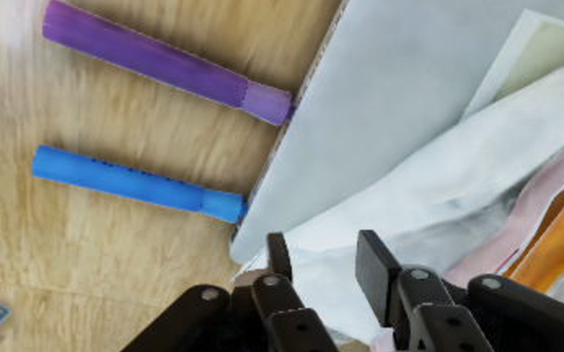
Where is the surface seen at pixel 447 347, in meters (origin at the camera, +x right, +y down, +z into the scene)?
(0.035, 0.036, 0.085)

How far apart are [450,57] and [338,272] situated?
0.448 feet

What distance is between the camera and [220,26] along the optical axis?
200 mm

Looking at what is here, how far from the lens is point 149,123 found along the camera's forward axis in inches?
8.78

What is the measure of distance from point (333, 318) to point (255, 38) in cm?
19.9

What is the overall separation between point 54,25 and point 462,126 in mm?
201

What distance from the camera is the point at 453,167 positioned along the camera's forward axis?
219 millimetres

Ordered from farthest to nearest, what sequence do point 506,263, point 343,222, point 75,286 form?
point 75,286 → point 343,222 → point 506,263

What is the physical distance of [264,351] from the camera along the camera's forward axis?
116 mm

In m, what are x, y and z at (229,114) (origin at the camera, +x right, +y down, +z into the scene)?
(-0.030, -0.033, 0.227)

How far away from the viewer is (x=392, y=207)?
236 mm

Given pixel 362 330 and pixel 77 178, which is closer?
pixel 77 178

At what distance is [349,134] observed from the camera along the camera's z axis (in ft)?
0.730

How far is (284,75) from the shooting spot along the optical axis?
0.218m

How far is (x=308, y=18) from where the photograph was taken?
0.204m

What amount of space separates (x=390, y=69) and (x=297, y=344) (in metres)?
0.157
